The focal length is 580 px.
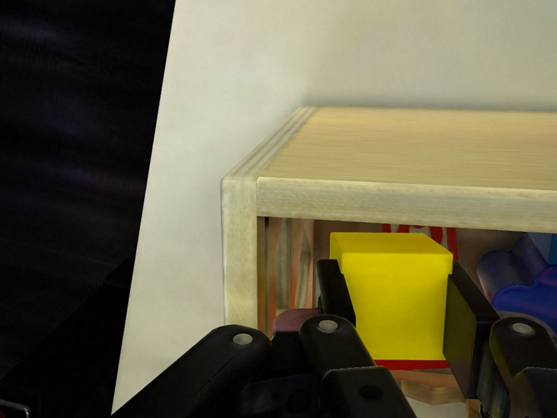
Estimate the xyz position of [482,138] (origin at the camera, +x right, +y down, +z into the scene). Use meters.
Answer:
(0.068, -0.023, 0.193)

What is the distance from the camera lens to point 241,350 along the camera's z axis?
115 millimetres

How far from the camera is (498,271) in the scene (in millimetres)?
244

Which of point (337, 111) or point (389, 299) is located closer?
point (389, 299)

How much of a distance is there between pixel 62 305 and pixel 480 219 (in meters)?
1.236

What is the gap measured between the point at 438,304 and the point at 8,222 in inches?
47.59

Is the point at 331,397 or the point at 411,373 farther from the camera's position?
the point at 411,373

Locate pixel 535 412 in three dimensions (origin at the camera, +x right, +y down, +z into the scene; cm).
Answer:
(4.2, 3.3, 9.5)

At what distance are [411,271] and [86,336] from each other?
20.76 inches

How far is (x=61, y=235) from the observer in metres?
1.192

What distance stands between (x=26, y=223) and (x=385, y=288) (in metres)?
1.177

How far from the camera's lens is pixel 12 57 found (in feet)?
3.595

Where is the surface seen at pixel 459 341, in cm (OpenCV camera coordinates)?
(4.5, 3.3, 14.5)

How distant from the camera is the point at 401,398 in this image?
3.68 inches

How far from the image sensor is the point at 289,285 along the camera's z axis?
0.211 meters

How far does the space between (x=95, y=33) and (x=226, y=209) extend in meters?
1.015

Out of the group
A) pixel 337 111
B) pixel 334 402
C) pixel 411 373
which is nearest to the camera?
pixel 334 402

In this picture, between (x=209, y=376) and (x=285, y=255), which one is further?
(x=285, y=255)

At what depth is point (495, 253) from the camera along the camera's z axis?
0.261 meters

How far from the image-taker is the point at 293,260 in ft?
0.708

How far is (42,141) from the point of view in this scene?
1137mm

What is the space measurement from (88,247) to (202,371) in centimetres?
114.6

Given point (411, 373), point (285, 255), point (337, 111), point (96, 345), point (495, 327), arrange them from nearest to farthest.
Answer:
point (495, 327), point (285, 255), point (337, 111), point (411, 373), point (96, 345)
